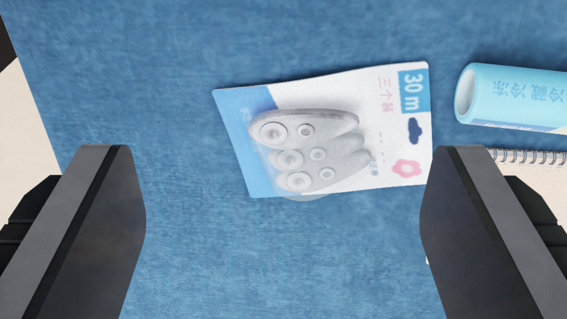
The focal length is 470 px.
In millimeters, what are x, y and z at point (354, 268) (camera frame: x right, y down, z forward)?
(79, 122, 528)

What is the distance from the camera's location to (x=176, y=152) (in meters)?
0.436

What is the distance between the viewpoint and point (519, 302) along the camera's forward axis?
53mm

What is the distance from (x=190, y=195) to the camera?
47.0 cm

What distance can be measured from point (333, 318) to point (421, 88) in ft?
1.114

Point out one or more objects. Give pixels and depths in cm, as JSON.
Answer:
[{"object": "blue cylinder", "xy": [527, 89], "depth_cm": 33.4}]

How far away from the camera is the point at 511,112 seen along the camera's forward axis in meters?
0.337

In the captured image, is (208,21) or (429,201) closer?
(429,201)

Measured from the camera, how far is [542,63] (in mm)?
362

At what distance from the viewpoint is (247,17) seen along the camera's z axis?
0.351 meters

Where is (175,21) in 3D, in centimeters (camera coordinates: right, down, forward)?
(-8.1, -10.4, 35.6)

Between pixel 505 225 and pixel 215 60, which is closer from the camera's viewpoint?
pixel 505 225

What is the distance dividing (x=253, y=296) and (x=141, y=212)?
509 mm

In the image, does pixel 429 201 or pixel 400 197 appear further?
pixel 400 197

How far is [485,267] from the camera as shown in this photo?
62 millimetres

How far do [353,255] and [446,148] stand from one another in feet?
1.487

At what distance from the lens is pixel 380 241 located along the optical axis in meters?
0.498

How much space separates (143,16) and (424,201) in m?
0.320
